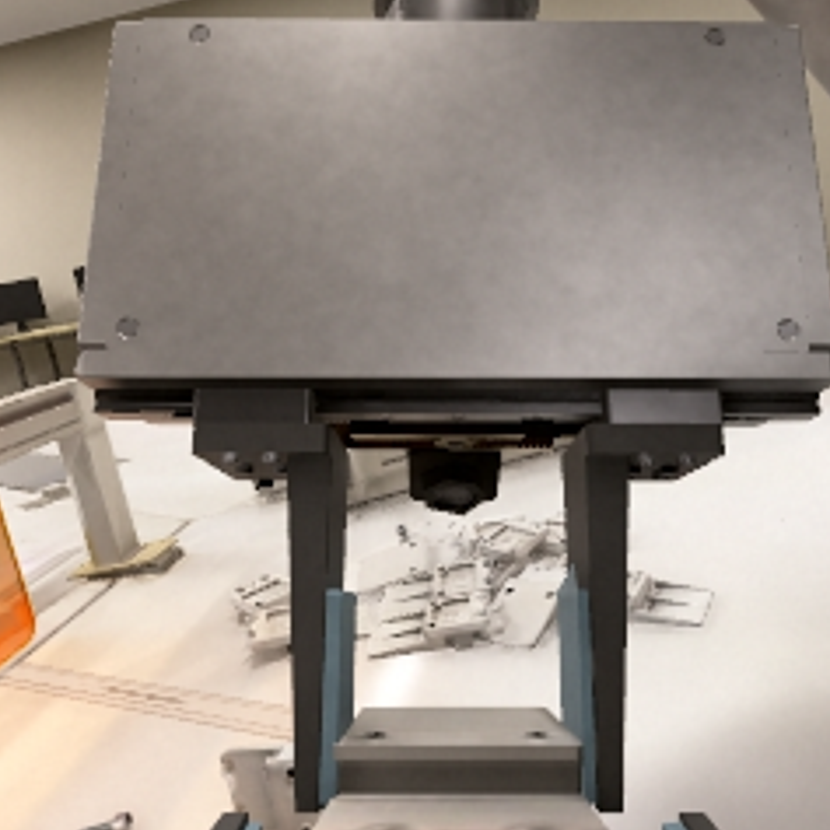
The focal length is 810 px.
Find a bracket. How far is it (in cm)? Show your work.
Pixel: (499, 775)
Opposite edges: (325, 805), (590, 805)
Size in the image = 590 − 325 = 265 px
Actual size ≈ 4.6 cm
Distance from the camera = focal length × actual size ÷ size in the image = 810 × 4.6 ÷ 265 = 14.1 cm
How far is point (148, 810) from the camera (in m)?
0.421
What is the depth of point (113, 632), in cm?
65.0
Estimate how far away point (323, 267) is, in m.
0.164
